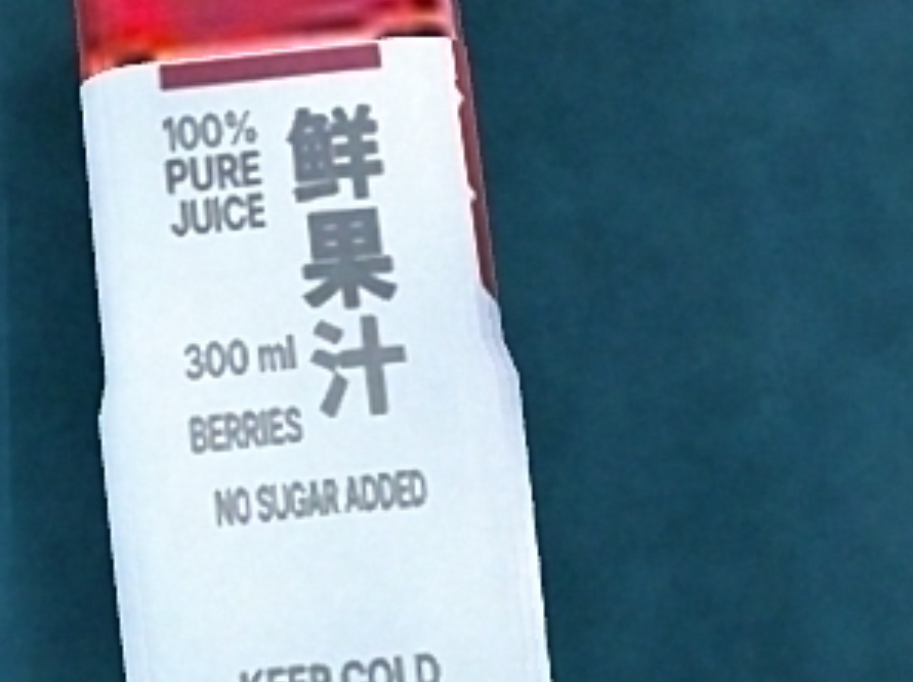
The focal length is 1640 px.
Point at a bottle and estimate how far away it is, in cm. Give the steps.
Location: (336, 241)
Edges: (105, 474), (525, 430)
Apparent size = √((525 - 105)² + (474 - 430)²) = 422 px
Actual size ≈ 5.8 cm
Distance from the camera = focal length × actual size / apparent size = 1640 × 5.8 / 422 = 22.5 cm
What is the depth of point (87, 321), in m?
0.28
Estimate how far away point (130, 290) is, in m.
0.23
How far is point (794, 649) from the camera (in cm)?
27.2
